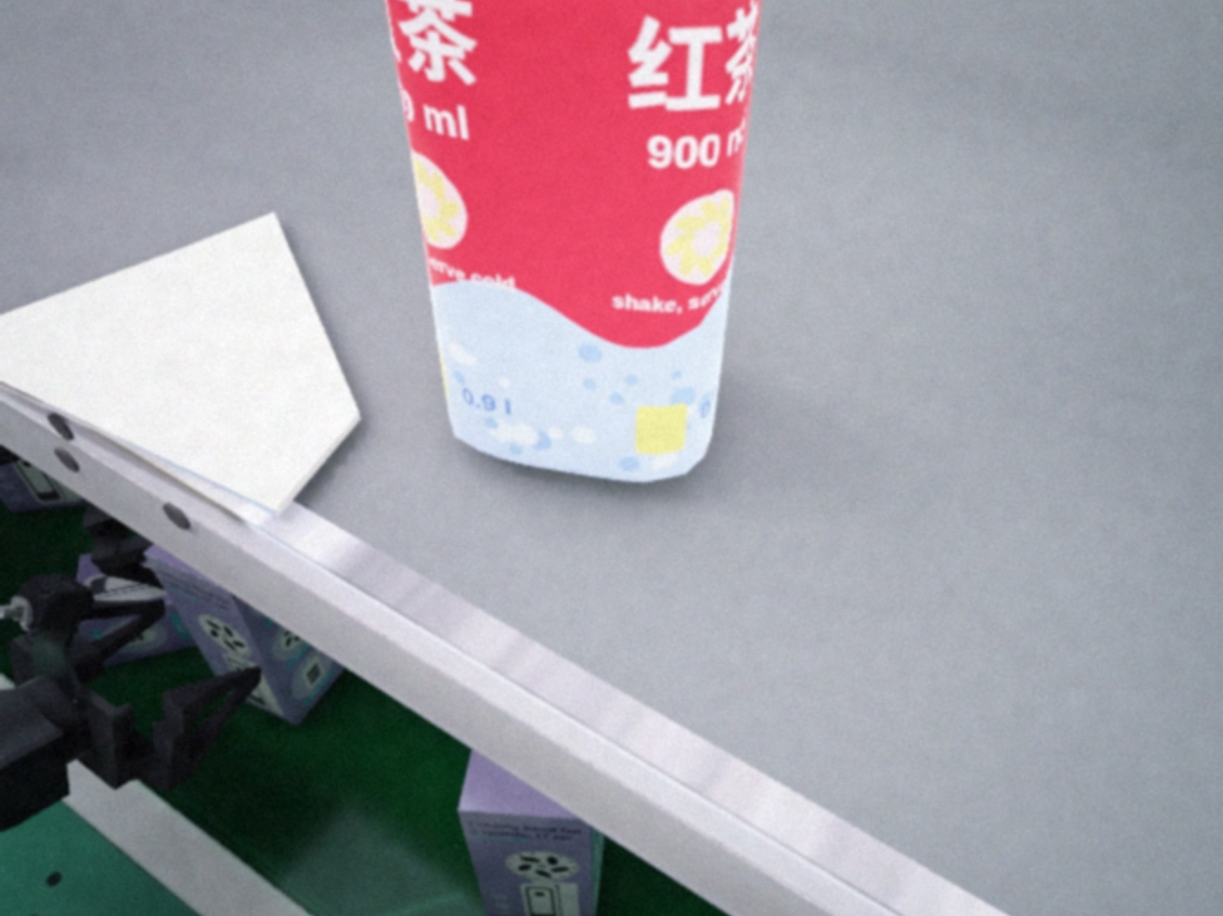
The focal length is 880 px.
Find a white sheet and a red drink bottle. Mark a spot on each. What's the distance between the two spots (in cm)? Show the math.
White sheet: pixel (261, 422), depth ≈ 27.8 cm
Red drink bottle: pixel (610, 369), depth ≈ 23.9 cm
Offset across the image ≈ 11.5 cm
Depth offset = 27.8 - 23.9 = 3.9 cm
Distance = sqrt(offset across the image^2 + depth offset^2) = sqrt(11.5^2 + 3.9^2) = 12.1 cm
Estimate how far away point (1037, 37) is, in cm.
60.8
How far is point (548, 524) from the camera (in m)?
0.265
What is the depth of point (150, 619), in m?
0.649
